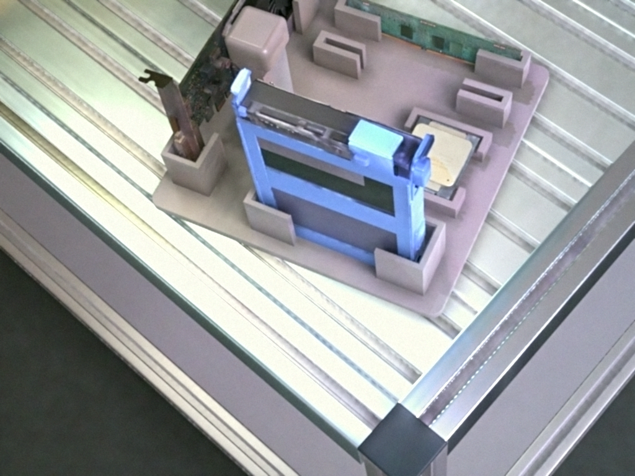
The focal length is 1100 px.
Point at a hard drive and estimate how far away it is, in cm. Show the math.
Position in the image: (307, 155)
Opposite edges: (242, 143), (423, 207)
Apparent size = sqrt((423 - 242)**2 + (207 - 143)**2) = 192 px
Actual size ~ 11.4 cm
Depth = focal length * actual size / apparent size = 1100 * 11.4 / 192 = 65.3 cm
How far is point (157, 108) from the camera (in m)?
0.83
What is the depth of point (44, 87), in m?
0.84
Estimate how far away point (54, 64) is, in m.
0.84
